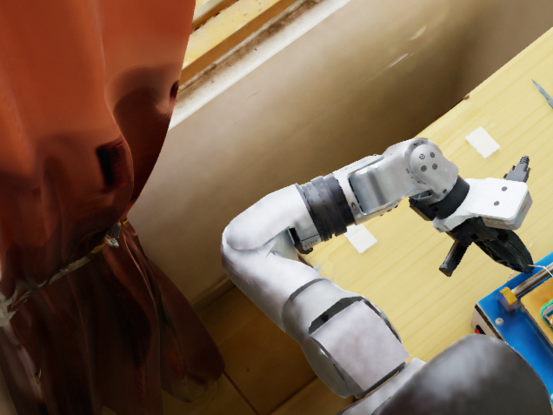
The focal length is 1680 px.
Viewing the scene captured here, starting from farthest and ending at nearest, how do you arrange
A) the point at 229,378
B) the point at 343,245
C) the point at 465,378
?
the point at 229,378
the point at 343,245
the point at 465,378

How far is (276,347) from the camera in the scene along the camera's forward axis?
263.6 centimetres

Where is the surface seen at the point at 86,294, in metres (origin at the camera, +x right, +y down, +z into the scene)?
(-0.231, 0.106, 2.047)

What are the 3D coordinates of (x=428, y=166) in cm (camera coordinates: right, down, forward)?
(15.5, -4.2, 171.2)

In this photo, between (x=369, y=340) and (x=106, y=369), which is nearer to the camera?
(x=369, y=340)

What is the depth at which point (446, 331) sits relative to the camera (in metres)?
1.87

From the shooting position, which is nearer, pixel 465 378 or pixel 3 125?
pixel 465 378

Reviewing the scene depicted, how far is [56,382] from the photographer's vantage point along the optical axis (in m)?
2.25

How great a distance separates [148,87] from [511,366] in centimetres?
51.8

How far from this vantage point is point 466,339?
1.36m

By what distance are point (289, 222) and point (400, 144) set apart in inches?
5.78

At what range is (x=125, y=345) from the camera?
7.124ft

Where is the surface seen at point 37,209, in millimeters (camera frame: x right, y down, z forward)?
(-240, 2, 1695)

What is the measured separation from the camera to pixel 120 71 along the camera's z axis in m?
1.62

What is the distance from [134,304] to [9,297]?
0.20 m

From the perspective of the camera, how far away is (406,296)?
1.88 meters

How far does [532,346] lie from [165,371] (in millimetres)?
760

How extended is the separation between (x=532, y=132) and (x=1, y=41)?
0.73 meters

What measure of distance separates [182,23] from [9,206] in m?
0.29

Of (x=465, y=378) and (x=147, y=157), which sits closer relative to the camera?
(x=465, y=378)

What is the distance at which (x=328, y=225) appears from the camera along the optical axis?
169.2 cm

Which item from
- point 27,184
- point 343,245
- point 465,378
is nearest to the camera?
point 465,378

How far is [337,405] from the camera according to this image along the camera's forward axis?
2605 millimetres
